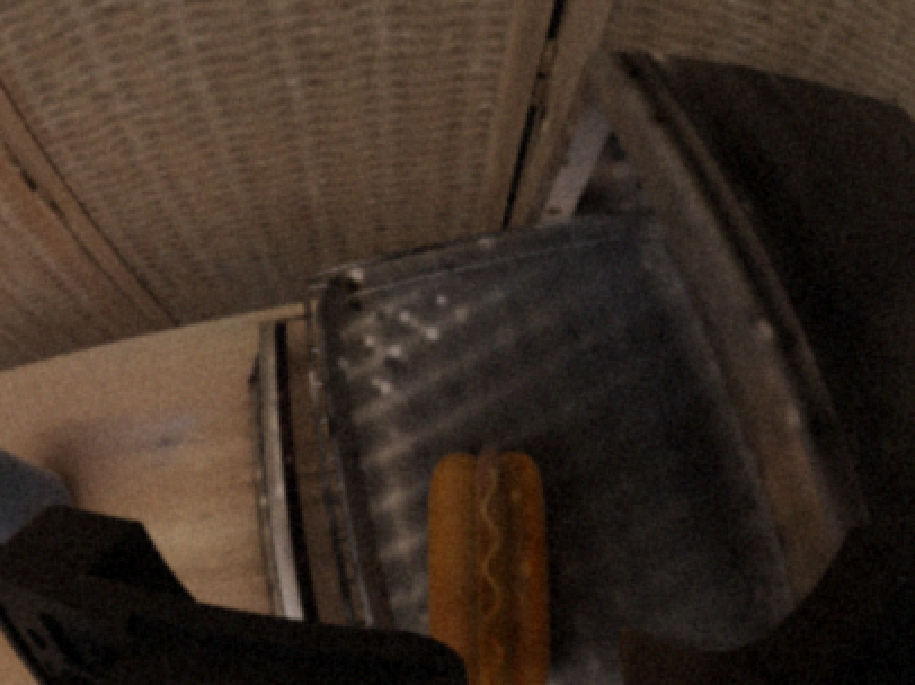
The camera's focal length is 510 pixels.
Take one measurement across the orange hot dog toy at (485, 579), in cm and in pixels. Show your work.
True size ~ 4.6 cm
Edges: (428, 579), (547, 579)
Size in pixels = 547 - 428 = 119 px
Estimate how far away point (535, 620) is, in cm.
17.7
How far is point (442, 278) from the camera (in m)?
0.262
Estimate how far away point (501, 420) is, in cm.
23.3
